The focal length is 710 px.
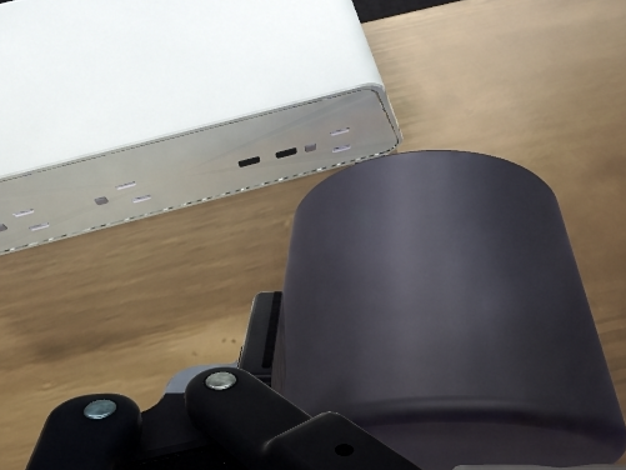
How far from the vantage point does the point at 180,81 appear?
0.248 m

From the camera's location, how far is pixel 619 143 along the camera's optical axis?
294mm

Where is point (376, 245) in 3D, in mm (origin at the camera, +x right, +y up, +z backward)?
(17, -3, -185)

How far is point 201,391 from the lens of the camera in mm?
112

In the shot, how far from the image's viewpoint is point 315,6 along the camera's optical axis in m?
0.259

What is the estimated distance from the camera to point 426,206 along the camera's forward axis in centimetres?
18.8

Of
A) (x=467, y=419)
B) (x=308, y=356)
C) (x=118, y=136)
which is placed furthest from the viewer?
(x=118, y=136)

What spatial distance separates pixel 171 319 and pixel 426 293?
0.130 metres

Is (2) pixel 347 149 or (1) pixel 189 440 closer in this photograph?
(1) pixel 189 440

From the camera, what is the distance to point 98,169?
9.74 inches

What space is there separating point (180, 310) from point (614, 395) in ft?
0.517

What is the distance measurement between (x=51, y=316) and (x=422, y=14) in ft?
0.680

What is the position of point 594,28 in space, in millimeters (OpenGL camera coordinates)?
(125, 92, -319)

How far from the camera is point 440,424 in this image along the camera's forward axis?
0.161 metres

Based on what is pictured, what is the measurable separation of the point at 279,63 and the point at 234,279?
8.5 cm

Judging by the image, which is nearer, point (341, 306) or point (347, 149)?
point (341, 306)

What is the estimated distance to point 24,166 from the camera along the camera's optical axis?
23.7cm

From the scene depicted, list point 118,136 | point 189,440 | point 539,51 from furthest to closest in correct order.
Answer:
1. point 539,51
2. point 118,136
3. point 189,440

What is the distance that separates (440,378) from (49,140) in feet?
0.513

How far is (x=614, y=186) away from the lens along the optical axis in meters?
0.287

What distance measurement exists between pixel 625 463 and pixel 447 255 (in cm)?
12.2

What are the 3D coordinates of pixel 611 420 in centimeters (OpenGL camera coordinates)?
(7.1, -4.4, -17.1)

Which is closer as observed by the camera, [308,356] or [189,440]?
[189,440]
